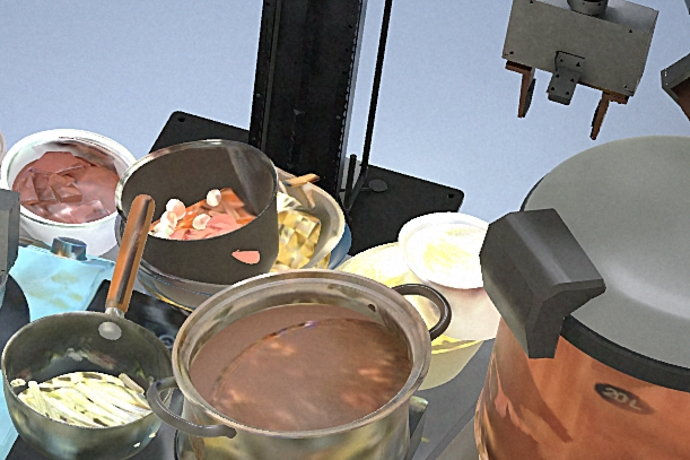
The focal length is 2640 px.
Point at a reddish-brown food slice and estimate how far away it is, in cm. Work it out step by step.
Position in the image: (51, 166)
Edges: (35, 163), (81, 163)
Size in pixels = 81 − 35 = 46 px
Real size ≈ 5.6 cm
Distance = focal length × real size / size in pixels = 2640 × 5.6 / 46 = 321.4 cm
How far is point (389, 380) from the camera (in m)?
2.840
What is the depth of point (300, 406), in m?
2.803
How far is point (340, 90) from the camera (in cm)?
371.1
